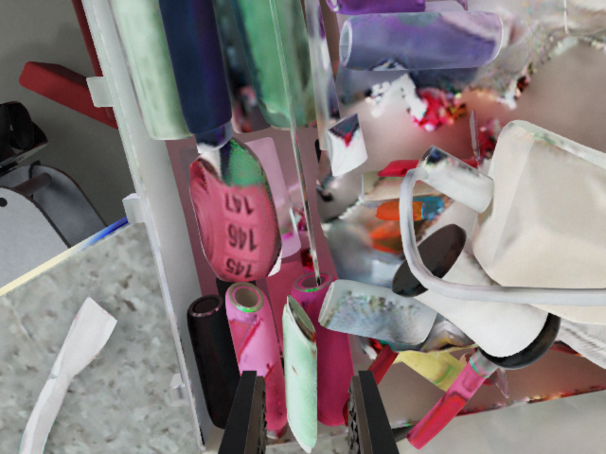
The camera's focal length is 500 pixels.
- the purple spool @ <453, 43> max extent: 4.5 centimeters.
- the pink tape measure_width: 2.6 centimeters.
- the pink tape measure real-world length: 4.2 centimeters.
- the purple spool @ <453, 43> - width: 1.5 centimeters.
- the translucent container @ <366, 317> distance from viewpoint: 16.2 centimeters.
